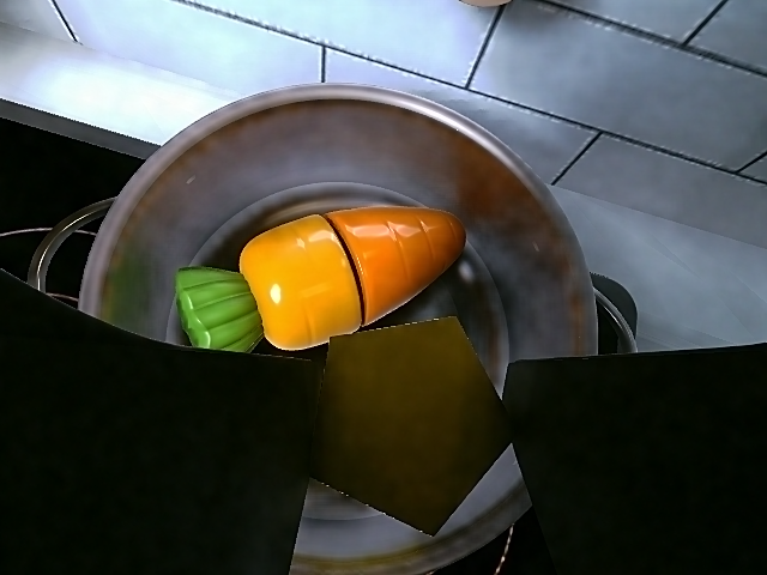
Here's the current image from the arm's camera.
Could you estimate how far the yellow block is from the camera? (Unit: centimetres)
9.0 centimetres
The yellow block width? (Unit: centimetres)
3.7 centimetres
Report the depth value at the toy carrot at (x=421, y=244). (Unit: centimetres)
14.2 centimetres
